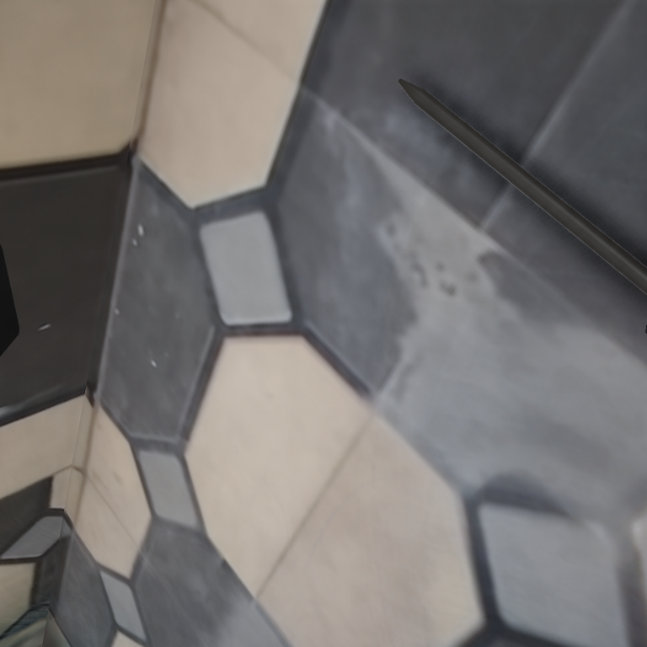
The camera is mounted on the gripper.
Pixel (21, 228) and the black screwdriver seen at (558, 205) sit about twenty-one centimetres from each other.
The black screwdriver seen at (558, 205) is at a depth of fifteen centimetres.
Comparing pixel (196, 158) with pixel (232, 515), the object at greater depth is pixel (232, 515).
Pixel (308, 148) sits twenty-one centimetres from the camera.
